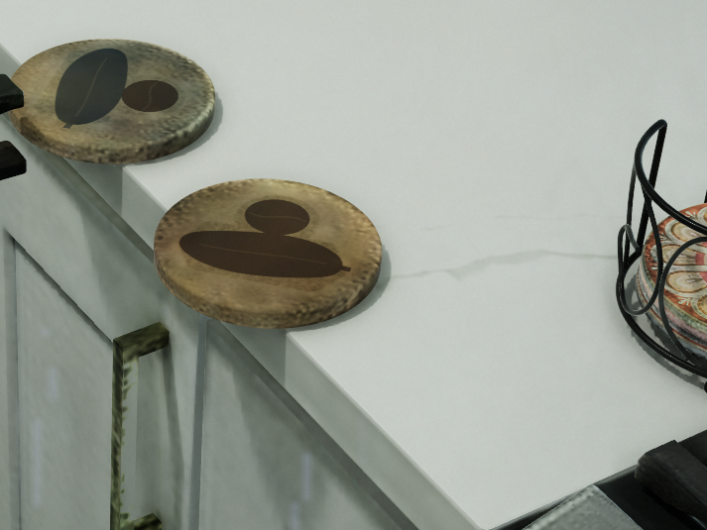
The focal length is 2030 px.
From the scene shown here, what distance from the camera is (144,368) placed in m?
1.042

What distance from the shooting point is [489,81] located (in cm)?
103.1

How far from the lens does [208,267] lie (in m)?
0.870

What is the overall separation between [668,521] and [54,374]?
1.593 feet

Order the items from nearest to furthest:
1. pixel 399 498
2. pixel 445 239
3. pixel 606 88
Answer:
pixel 399 498 < pixel 445 239 < pixel 606 88

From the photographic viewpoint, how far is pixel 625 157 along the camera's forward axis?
0.984 m

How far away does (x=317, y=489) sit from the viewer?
0.911 metres

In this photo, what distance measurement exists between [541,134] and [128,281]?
0.221m

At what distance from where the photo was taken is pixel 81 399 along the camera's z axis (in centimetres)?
113.4

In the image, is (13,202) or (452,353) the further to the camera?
(13,202)

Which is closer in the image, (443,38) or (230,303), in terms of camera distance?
(230,303)

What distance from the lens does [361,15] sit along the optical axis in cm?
107.7

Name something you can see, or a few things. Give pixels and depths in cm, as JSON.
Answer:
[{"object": "round coaster", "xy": [173, 94], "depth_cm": 98.0}]

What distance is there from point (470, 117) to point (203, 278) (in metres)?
0.201

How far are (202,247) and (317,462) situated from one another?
11.0 centimetres

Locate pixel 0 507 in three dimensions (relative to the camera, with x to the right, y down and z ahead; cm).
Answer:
(-22.5, 15.5, 128.3)

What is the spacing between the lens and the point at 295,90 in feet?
3.318

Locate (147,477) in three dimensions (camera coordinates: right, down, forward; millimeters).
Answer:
(-110, 114, 1082)
